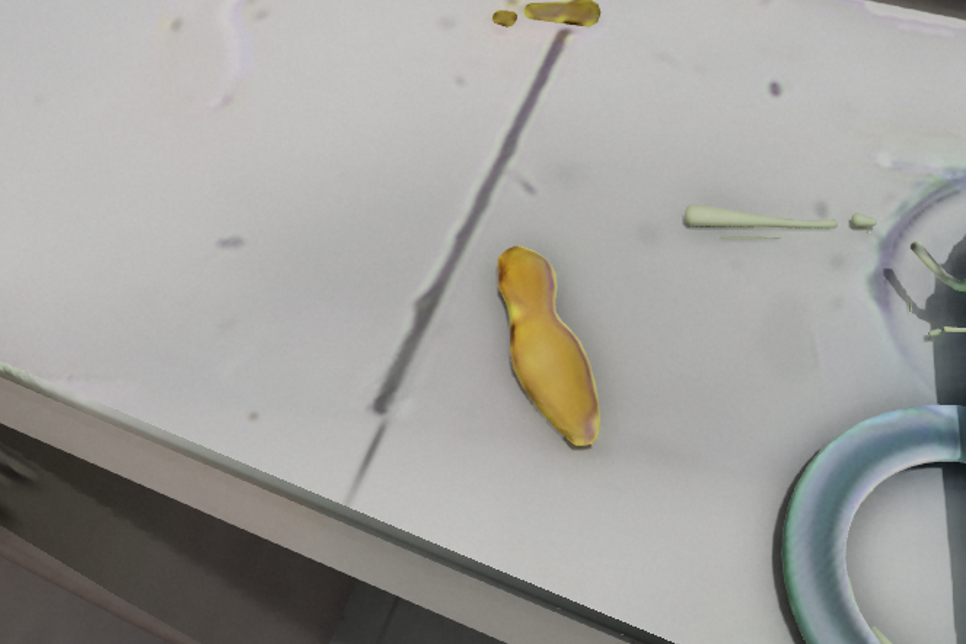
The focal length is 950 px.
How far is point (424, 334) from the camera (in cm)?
22.0
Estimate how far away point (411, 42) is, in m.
0.262
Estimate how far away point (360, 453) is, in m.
0.207
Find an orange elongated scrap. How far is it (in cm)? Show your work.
Location: (576, 405)
Edge pixels: (511, 360), (575, 336)
Size in the image = sqrt((575 - 511)^2 + (360 - 336)^2) = 68 px
Real size ≈ 1.5 cm
Depth = focal length * real size / size in the image = 950 * 1.5 / 68 = 21.0 cm
